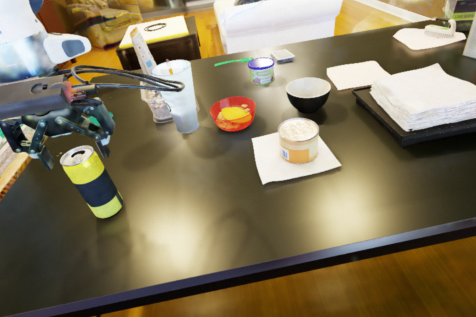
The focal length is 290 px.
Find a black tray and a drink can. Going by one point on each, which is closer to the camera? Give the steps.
Black tray: at (368, 102), depth: about 70.4 cm
Drink can: at (108, 197), depth: about 52.6 cm
Comparison: 52.6 < 70.4
Answer: drink can
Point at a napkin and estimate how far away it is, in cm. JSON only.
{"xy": [282, 169], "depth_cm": 59.3}
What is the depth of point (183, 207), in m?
0.549
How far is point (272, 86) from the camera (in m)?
0.921
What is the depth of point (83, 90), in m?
0.344
